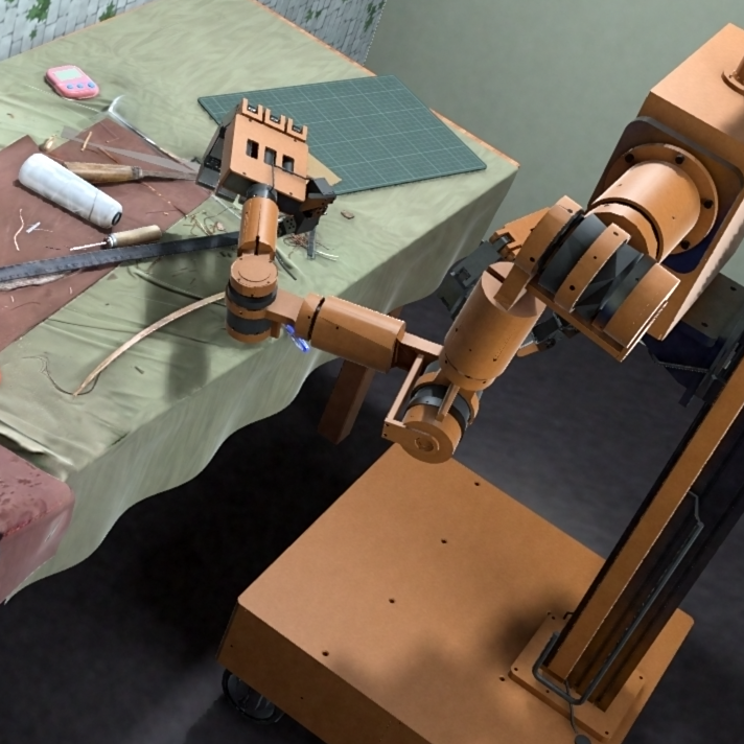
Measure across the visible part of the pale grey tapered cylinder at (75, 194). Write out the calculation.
Real size ≈ 16.5 cm
Endpoints: (23, 164), (119, 219)
Size in the image = √((119 - 23)² + (219 - 164)²) = 111 px
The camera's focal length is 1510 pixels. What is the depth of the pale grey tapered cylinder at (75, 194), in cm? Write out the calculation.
Distance from the camera = focal length · real size / size in the image = 1510 · 16.5 / 111 = 224.5 cm
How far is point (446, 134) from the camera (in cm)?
275.1
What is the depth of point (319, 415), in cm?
324.8
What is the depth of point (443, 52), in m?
3.75
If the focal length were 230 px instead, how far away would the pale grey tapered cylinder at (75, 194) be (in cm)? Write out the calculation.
Distance from the camera = focal length · real size / size in the image = 230 · 16.5 / 111 = 34.2 cm
